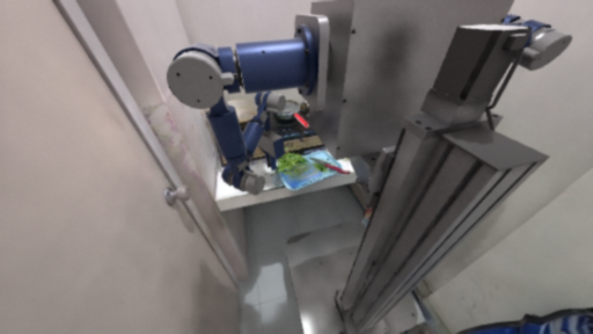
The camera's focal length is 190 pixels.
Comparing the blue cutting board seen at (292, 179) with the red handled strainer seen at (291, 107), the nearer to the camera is the blue cutting board.
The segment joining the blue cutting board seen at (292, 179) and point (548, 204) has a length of 826 millimeters.
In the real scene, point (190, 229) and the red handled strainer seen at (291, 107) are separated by 793 millimeters, point to point.
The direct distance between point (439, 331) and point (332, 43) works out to 1535 millimeters.
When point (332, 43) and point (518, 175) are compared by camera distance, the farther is point (332, 43).
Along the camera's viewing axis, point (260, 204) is 1817 millimeters out.
